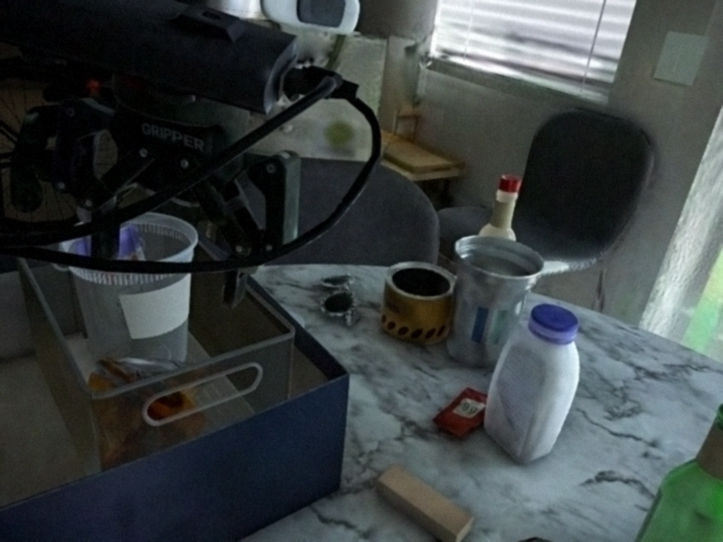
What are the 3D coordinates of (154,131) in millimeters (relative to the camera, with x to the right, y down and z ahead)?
(-117, -79, 329)

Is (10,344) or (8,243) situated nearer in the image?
(8,243)

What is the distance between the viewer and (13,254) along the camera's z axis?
0.595 ft

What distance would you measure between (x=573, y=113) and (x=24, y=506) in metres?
1.771

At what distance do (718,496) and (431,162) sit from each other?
1.935 metres

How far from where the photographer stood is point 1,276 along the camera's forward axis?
53.3 centimetres

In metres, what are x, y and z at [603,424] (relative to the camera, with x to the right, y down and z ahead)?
(0.239, 0.152, 0.572)

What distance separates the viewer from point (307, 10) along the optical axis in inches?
12.14

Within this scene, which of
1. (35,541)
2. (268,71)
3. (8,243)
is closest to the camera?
(8,243)

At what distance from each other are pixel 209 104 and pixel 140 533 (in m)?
0.260

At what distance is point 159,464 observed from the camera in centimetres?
33.8

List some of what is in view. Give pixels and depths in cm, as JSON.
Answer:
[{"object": "white bottle", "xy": [532, 387], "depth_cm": 47.9}, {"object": "chair", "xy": [578, 183], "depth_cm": 176.1}, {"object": "wooden block", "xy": [397, 486], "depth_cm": 45.9}, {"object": "gold can", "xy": [407, 306], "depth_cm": 64.4}, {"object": "grey metal cup", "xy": [482, 263], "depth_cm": 65.4}, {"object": "small red packet", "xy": [458, 418], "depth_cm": 54.2}]

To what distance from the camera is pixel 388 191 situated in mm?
1080

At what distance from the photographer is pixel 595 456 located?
20.93 inches

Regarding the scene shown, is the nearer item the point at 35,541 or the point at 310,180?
the point at 35,541

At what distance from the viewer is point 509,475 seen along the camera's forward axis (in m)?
0.501

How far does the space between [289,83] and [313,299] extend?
0.513 meters

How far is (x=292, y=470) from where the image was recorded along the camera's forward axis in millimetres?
419
